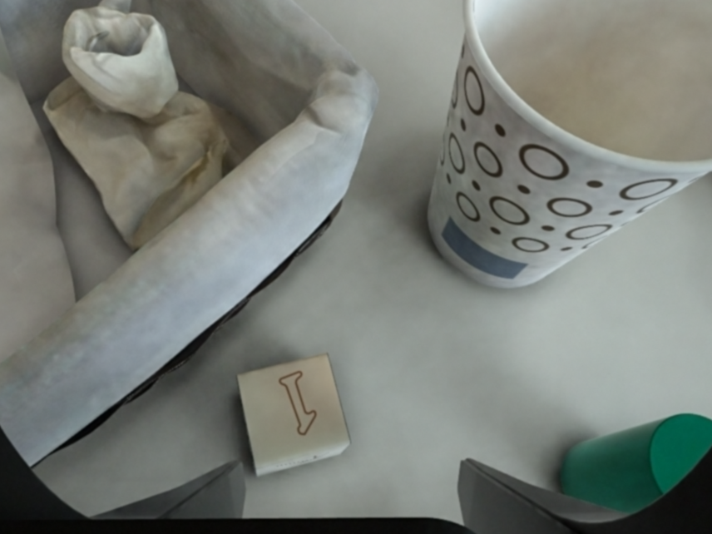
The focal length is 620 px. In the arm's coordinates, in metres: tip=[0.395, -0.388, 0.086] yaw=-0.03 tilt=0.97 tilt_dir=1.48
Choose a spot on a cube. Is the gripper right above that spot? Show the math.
Cube: pixel (276, 412)
Going straight down, the gripper lands at: (333, 488)
Error right in the image ≈ -0.021 m
Error up in the image ≈ 0.020 m
Image right, in the arm's axes = (cos(yaw), sin(yaw)) = (cos(-0.03), sin(-0.03)) = (1.000, -0.030)
Image up, in the arm's axes = (-sin(yaw), cos(yaw)) = (0.030, 1.000)
Move = error right × image right + error up × image up = -0.021 × (1.000, -0.030) + 0.020 × (0.030, 1.000) = (-0.020, 0.021) m
Target = tip + move = (0.395, -0.388) + (-0.020, 0.021) = (0.375, -0.367) m
Distance to move = √((-0.020)² + 0.021²) = 0.029 m
Lined up (within 0.02 m)? 0.029 ≥ 0.02, so no
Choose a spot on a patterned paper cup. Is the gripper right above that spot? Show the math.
Patterned paper cup: pixel (565, 149)
Going straight down, the gripper lands at: (333, 488)
Error right in the image ≈ 0.049 m
Error up in the image ≈ 0.070 m
Image right, in the arm's axes = (cos(yaw), sin(yaw)) = (cos(-0.03), sin(-0.03)) = (1.000, -0.030)
Image up, in the arm's axes = (-sin(yaw), cos(yaw)) = (0.030, 1.000)
Move = error right × image right + error up × image up = 0.049 × (1.000, -0.030) + 0.070 × (0.030, 1.000) = (0.051, 0.069) m
Target = tip + move = (0.395, -0.388) + (0.051, 0.069) = (0.446, -0.319) m
Distance to move = √(0.051² + 0.069²) = 0.086 m
Lined up (within 0.02 m)? 0.086 ≥ 0.02, so no
